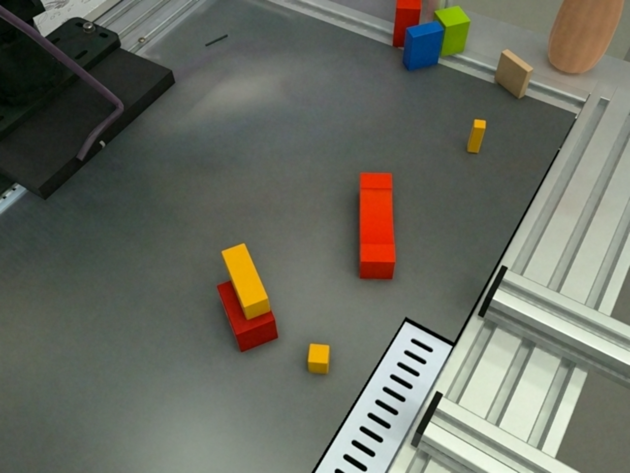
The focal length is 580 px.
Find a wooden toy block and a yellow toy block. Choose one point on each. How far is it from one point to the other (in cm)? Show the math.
Wooden toy block: at (509, 62), depth ~ 56.2 cm
Yellow toy block: at (242, 264), depth ~ 41.3 cm
Difference across the image ~ 30.4 cm
Depth difference = 56.2 - 41.3 = 14.9 cm
Total distance = sqrt(difference across the image**2 + depth difference**2) = sqrt(30.4**2 + 14.9**2) = 33.9 cm
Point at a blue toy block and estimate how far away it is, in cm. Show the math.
Pixel: (426, 51)
Edge pixels: (420, 67), (425, 23)
Span in pixels = sqrt((425 - 420)**2 + (67 - 23)**2) = 44 px
Actual span ~ 4.4 cm
Distance from the camera = focal length * actual span / span in pixels = 580 * 4.4 / 44 = 58.0 cm
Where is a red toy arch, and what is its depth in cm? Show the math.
Pixel: (371, 189)
Edge pixels: (359, 226), (392, 226)
Span in pixels = 392 - 359 = 33 px
Actual span ~ 2.7 cm
Distance from the camera = focal length * actual span / span in pixels = 580 * 2.7 / 33 = 47.5 cm
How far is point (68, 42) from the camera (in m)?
0.61
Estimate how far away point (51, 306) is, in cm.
45.7
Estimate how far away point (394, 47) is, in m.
0.63
